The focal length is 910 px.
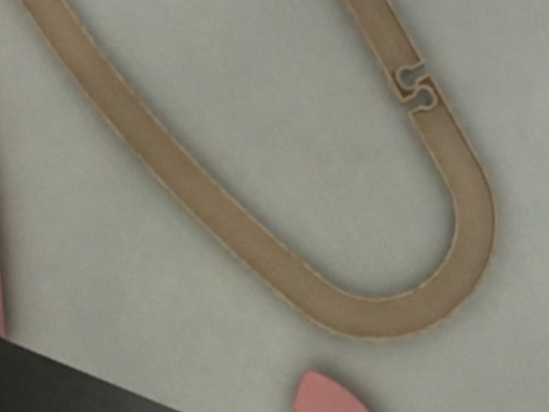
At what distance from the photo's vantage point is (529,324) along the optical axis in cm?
27.5

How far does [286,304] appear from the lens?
285 mm

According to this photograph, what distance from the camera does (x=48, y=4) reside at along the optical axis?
12.26 inches

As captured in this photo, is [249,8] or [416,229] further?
[249,8]

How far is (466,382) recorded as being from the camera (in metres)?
0.274

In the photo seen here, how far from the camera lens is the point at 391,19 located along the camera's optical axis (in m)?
0.297

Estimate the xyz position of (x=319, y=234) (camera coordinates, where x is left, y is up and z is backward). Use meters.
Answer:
(-0.014, -0.009, -0.288)

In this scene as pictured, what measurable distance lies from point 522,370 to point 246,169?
0.349 feet

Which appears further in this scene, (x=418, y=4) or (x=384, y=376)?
(x=418, y=4)

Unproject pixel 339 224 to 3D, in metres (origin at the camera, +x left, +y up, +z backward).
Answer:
(-0.020, -0.006, -0.288)

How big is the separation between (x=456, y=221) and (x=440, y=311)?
0.028 m

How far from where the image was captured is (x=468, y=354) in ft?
0.904

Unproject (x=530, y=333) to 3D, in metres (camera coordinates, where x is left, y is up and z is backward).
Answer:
(-0.078, -0.039, -0.275)

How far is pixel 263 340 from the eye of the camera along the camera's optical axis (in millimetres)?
283

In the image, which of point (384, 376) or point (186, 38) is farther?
point (186, 38)

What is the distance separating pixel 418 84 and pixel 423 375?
3.58 inches

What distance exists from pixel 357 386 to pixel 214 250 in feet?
0.203

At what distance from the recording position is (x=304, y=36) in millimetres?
302

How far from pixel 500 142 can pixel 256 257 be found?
85 millimetres

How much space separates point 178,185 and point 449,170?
3.39 inches

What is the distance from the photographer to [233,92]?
11.83 inches
